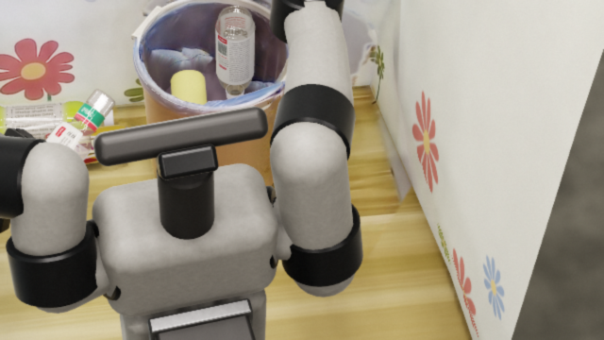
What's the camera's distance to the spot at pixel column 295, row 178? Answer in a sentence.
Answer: It's roughly 4.6 feet from the lens.
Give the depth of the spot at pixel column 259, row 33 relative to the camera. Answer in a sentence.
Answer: It's roughly 7.1 feet from the lens.
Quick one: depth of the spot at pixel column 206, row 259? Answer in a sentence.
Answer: It's 4.8 feet away.
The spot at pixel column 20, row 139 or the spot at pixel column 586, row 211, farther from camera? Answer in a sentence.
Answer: The spot at pixel column 586, row 211 is more distant.
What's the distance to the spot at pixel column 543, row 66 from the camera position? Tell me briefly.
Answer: Maybe 4.9 feet.
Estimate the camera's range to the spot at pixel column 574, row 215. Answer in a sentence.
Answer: The depth is 10.5 feet.
